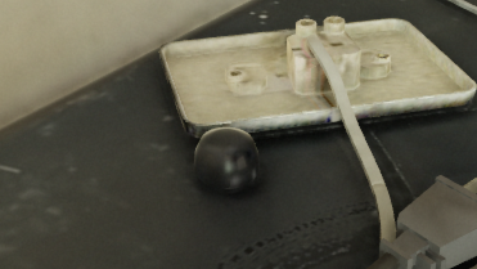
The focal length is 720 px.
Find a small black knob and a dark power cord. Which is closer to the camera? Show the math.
Small black knob: pixel (219, 147), depth ~ 25.3 cm
Dark power cord: pixel (459, 220), depth ~ 20.8 cm
Compare the depths: 20.8 < 25.3
Closer: dark power cord
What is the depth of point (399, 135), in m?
0.280
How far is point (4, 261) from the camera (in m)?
0.231
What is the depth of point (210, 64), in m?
0.329
